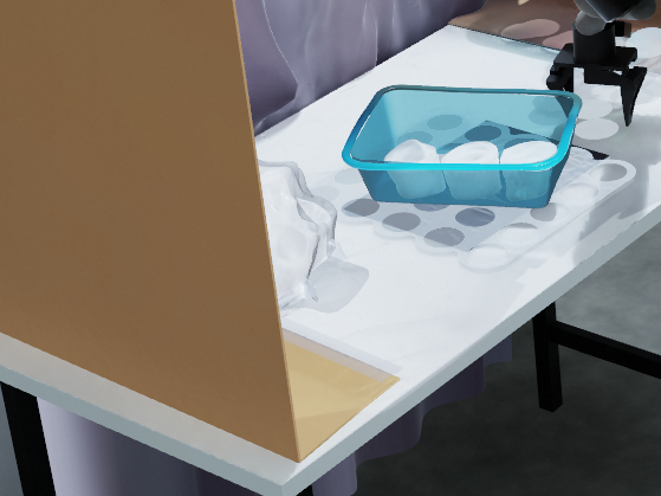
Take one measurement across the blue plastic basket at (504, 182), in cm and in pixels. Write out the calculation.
Actual size ≈ 29.7 cm
Edges: (346, 141), (571, 150)
Size in the image = √((571 - 346)² + (150 - 141)²) = 225 px
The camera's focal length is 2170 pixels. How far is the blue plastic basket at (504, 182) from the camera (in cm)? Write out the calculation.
Depth = focal length × actual size / size in the image = 2170 × 29.7 / 225 = 286.4 cm
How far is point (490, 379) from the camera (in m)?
3.792
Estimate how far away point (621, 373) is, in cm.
377.4
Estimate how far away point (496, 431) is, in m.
3.648
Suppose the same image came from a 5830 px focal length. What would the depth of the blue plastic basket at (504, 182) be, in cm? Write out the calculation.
Depth = focal length × actual size / size in the image = 5830 × 29.7 / 225 = 769.6 cm
